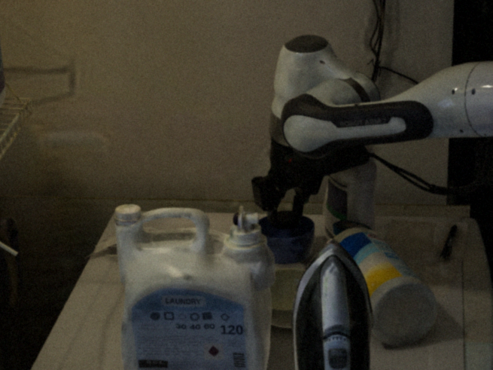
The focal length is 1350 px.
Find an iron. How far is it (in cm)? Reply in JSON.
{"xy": [322, 288], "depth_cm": 179.4}
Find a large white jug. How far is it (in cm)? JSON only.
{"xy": [211, 305], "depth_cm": 188.7}
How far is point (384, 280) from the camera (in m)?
2.036
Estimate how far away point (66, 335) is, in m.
2.136
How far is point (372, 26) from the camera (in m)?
2.463
